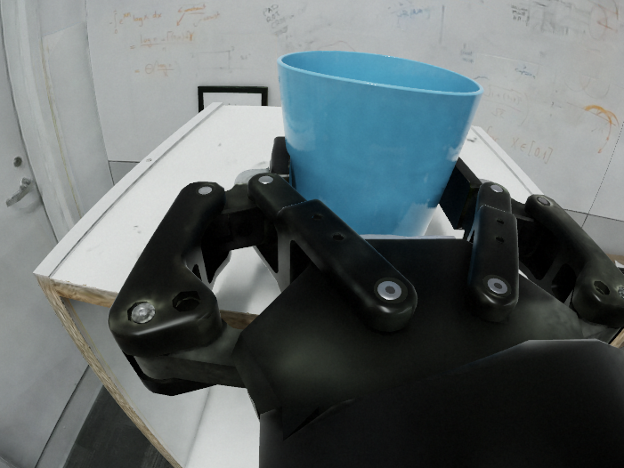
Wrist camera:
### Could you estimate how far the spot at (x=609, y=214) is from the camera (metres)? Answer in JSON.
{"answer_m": 1.208}

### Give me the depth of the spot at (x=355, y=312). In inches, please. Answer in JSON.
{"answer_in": 2.8}

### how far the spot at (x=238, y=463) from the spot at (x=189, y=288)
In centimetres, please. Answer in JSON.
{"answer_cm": 35.9}

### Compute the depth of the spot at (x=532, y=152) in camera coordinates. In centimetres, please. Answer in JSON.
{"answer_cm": 113.0}

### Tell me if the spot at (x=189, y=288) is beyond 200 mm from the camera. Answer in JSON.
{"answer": false}

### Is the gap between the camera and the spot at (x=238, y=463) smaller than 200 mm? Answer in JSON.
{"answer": false}

